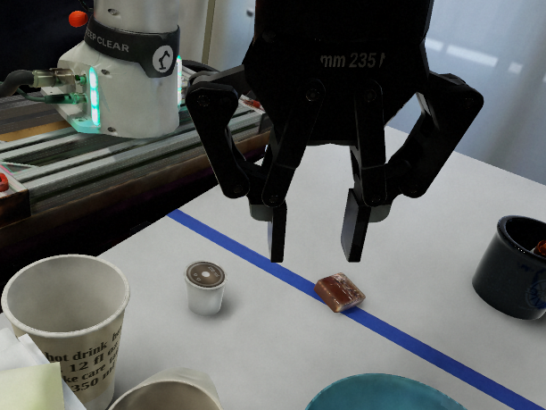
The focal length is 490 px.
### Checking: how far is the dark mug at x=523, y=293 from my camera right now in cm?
60.3

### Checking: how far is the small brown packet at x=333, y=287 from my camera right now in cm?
58.0

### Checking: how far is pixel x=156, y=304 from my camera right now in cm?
52.1

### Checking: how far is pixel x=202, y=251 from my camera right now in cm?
61.2

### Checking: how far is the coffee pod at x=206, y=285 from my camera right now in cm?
49.5

